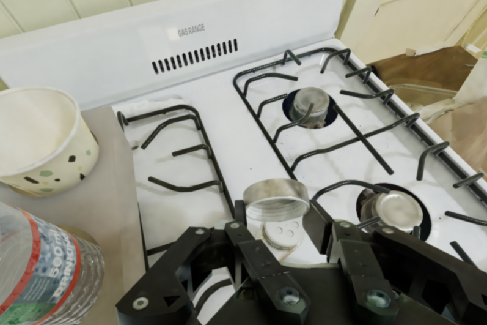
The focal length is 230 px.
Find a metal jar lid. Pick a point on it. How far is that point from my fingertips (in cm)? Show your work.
Where the fingertips would meet: pixel (274, 211), depth ≈ 16.9 cm
Metal jar lid: pixel (279, 206), depth ≈ 17.9 cm
Ahead = object depth - fingertip depth = 17.9 - 16.9 = 1.0 cm
Right of the fingertips ≈ 0.7 cm
Down from the fingertips ≈ -0.3 cm
Straight-line distance = sqrt(ahead^2 + right^2 + down^2) = sqrt(1.0^2 + 0.7^2 + (-0.3)^2) = 1.3 cm
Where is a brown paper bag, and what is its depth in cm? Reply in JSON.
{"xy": [425, 63], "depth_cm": 56.1}
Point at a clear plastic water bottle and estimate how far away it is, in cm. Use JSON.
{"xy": [11, 271], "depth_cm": 9.8}
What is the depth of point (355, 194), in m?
0.348
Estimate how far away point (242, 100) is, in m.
0.411
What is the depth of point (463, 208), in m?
0.333
